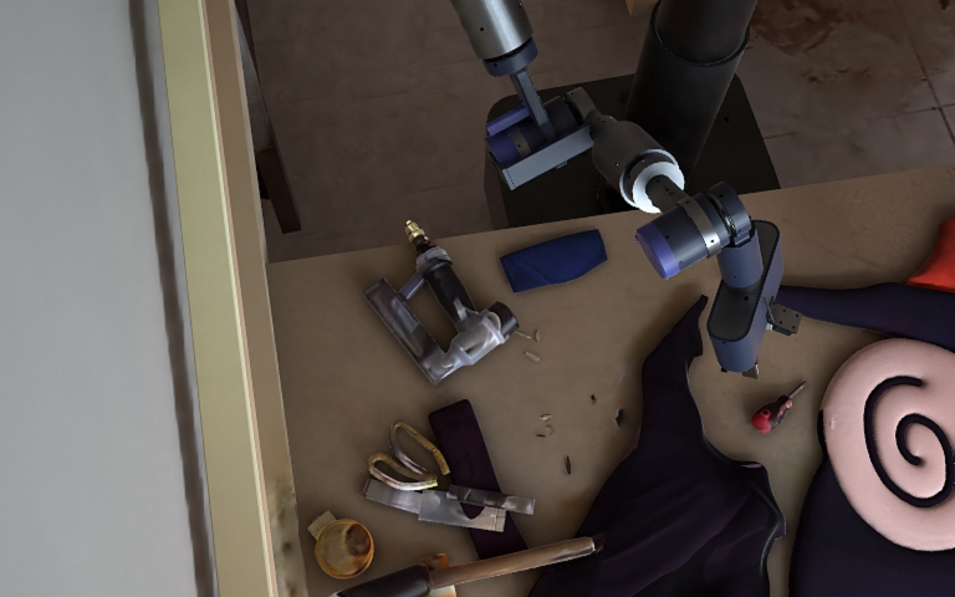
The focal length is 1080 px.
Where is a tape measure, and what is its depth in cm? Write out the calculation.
Position in the image: (346, 557)
Opposite edges: (336, 520), (352, 578)
Size in the image = √((352 − 336)² + (578 − 520)²) = 60 px
True size ≈ 7.4 cm
Distance = focal length × true size / size in the image = 1080 × 7.4 / 60 = 133.2 cm
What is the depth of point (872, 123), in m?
2.792
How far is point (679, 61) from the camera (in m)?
1.691
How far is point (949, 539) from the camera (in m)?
1.371
